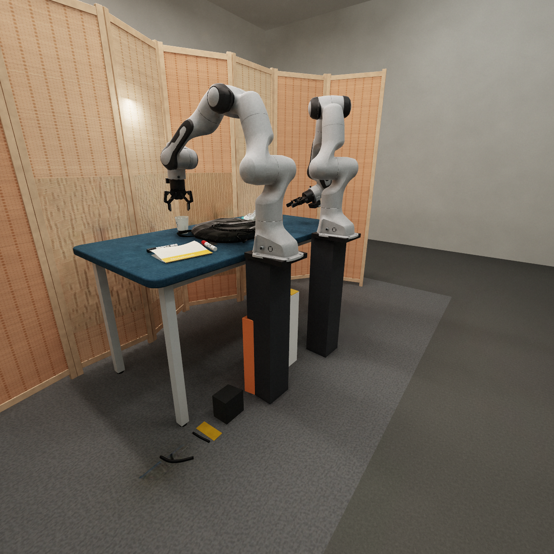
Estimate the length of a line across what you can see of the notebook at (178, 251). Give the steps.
Physical size ≈ 21.6 cm
Edge pixels: (154, 257), (204, 246)
Apparent size = √((204 − 154)² + (257 − 246)²) = 51 px
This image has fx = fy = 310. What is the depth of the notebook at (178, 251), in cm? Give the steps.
Distance = focal length × physical size ÷ apparent size = 310 × 21.6 ÷ 51 = 131.3 cm
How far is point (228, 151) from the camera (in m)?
2.171
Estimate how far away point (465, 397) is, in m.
1.547
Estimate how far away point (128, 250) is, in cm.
138.7
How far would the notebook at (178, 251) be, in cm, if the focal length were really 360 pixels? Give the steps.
Distance = focal length × physical size ÷ apparent size = 360 × 21.6 ÷ 51 = 152.5 cm
